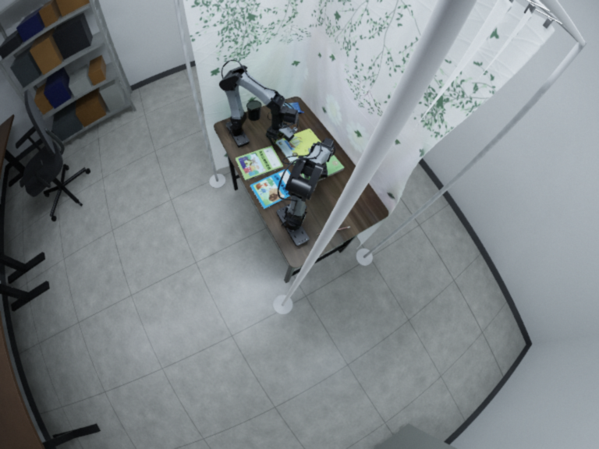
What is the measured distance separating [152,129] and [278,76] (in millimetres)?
1640

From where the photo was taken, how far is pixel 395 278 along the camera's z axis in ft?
6.50

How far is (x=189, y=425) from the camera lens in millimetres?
1377

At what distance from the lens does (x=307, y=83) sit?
1.43 meters

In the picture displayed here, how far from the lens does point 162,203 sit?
6.546ft

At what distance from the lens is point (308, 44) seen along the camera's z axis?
118.9 cm

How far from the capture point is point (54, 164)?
1495mm

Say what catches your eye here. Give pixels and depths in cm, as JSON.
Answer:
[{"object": "curtain", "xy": [501, 8], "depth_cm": 21.0}, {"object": "green cartoon book", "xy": [260, 164], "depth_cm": 134.8}]

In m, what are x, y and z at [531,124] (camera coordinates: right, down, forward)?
(1.619, -0.699, 1.236)

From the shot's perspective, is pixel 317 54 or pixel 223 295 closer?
pixel 317 54

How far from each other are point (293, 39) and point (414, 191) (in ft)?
5.74

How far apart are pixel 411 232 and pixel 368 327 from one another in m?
0.90

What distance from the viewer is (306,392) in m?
1.58

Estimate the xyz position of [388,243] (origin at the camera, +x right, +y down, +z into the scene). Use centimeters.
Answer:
(73.9, 15.8, 209.1)

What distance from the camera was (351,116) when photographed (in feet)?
3.83

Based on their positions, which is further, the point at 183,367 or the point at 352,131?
the point at 183,367

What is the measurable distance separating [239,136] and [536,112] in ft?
6.51

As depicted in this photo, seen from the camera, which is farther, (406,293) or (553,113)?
(406,293)
